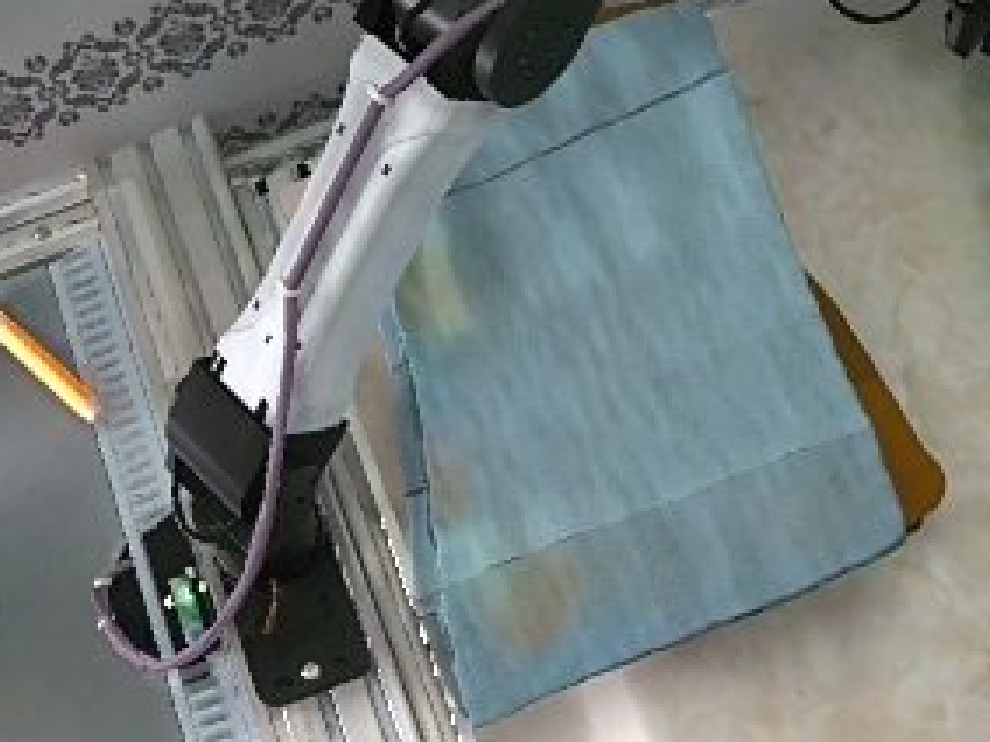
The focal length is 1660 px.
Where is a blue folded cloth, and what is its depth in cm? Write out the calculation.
Location: (592, 421)
Endpoints: (396, 434), (804, 269)
Size in pixels = √((804 − 396)² + (434 − 269)²) = 440 px
Real size ≈ 23.7 cm
Depth = focal length × real size / size in pixels = 1660 × 23.7 / 440 = 89.4 cm
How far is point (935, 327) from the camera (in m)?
0.962
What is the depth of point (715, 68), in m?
0.891
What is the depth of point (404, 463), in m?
0.932
